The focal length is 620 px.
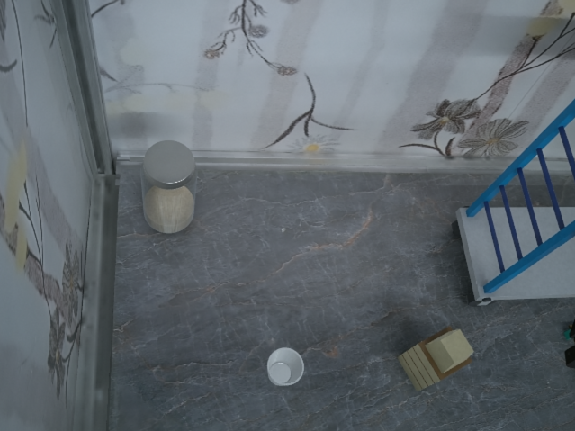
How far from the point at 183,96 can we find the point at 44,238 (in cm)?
28.8

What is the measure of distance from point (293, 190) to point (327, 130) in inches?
4.03

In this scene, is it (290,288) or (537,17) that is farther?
(290,288)

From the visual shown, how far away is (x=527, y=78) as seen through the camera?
0.859m

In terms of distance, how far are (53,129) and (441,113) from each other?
0.544m

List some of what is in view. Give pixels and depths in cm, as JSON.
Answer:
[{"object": "trolley", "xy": [551, 239], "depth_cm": 67.7}, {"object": "beige container", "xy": [438, 357], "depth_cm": 74.1}, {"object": "clear round container", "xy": [163, 203], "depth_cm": 76.1}]

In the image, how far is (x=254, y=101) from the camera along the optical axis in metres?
0.843

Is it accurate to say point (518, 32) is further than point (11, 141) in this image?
Yes

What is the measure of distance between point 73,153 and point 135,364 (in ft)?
0.895

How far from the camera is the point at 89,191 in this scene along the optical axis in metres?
0.887

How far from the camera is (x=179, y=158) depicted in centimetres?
73.9

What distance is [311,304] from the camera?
839 mm

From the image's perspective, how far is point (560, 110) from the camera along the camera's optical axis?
3.059 ft

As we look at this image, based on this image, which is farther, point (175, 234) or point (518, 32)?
point (175, 234)

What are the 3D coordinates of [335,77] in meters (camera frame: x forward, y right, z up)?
(0.817, 0.063, 0.182)

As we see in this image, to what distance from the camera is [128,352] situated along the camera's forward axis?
2.530 ft

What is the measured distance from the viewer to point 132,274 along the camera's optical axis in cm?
81.4

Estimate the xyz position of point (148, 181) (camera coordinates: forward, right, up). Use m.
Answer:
(0.735, -0.165, 0.041)
